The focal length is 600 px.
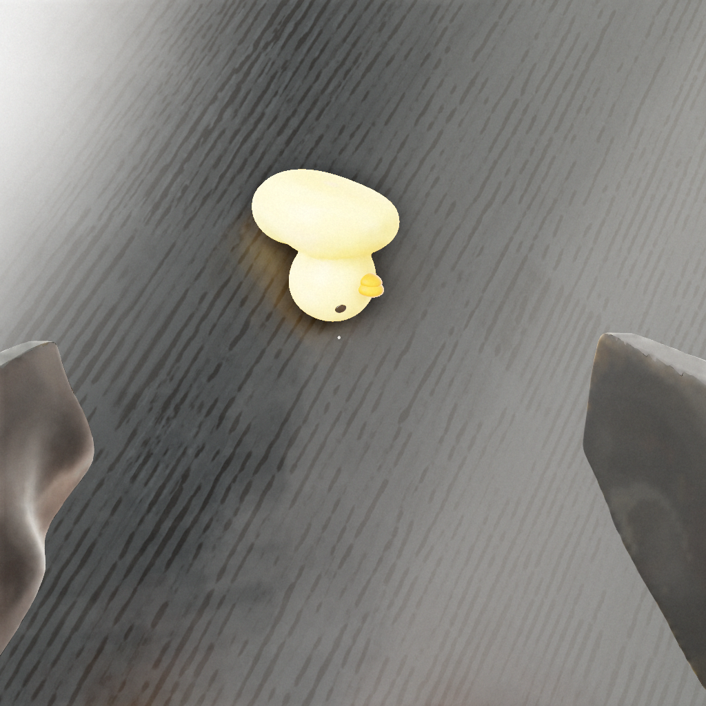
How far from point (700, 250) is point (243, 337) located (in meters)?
0.19

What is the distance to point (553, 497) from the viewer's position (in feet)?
0.72

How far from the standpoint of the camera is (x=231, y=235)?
8.22 inches

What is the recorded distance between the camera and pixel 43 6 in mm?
207

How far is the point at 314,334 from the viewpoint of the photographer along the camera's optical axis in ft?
0.69

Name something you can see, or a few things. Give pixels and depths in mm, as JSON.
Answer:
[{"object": "yellow rubber duck", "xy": [348, 219], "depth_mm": 174}]

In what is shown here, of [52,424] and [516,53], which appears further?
[516,53]

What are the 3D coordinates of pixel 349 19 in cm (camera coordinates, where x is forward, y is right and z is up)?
(22.9, -0.1, 12.6)

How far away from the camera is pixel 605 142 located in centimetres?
24.3

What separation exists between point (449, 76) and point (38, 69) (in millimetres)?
148

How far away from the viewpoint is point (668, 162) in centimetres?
24.8

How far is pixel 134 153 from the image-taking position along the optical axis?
0.677 feet

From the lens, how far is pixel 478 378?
219mm

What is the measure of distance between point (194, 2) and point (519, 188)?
0.452ft

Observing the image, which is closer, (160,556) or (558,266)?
(160,556)

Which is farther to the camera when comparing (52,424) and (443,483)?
(443,483)

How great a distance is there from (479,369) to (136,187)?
5.35 inches

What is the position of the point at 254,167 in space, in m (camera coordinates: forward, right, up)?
(0.214, -0.035, 0.066)
